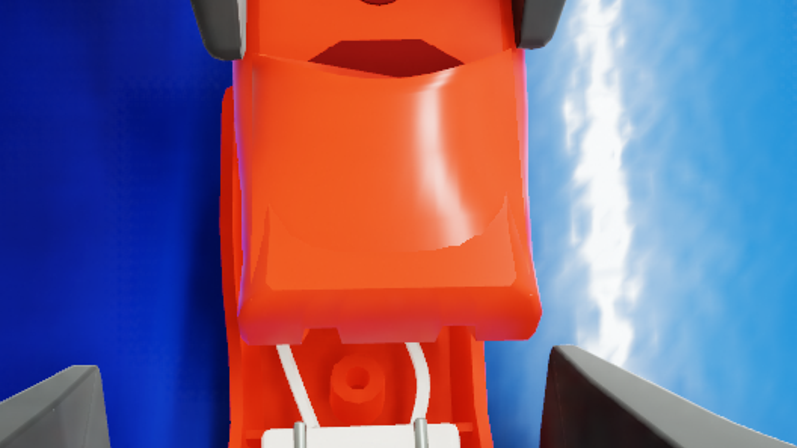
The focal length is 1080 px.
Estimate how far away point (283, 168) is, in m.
0.101
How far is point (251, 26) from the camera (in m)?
0.110
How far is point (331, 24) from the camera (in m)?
0.110
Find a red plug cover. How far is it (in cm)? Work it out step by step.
Pixel: (326, 97)
Endpoints: (234, 114), (528, 108)
Apparent size = sqrt((528 - 234)^2 + (114 - 108)^2) = 294 px
Real size ≈ 2.9 cm
Distance from the camera = focal length * real size / apparent size = 1080 * 2.9 / 294 = 10.7 cm
